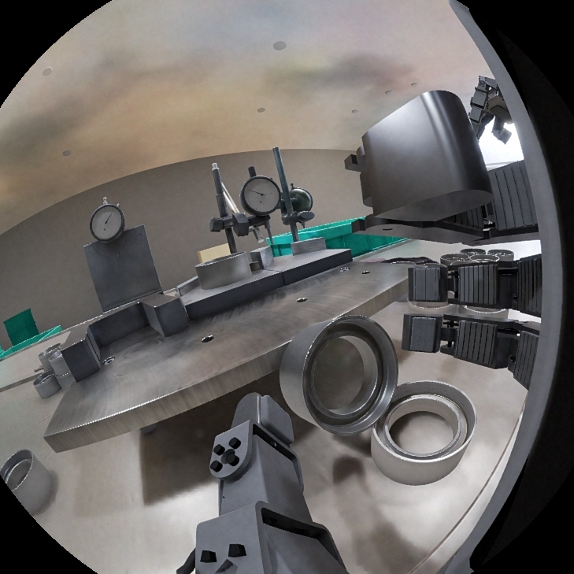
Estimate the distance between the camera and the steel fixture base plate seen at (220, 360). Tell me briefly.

137 mm from the camera.

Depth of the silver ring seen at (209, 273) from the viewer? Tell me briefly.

That's 264 mm.

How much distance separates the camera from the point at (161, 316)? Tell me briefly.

Looks like 190 mm.

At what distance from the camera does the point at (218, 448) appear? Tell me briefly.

The depth is 62 mm.

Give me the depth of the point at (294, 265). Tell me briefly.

It's 292 mm away.

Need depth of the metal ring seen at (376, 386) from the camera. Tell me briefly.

Roughly 133 mm.

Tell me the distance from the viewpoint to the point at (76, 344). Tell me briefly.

I'd say 131 mm.

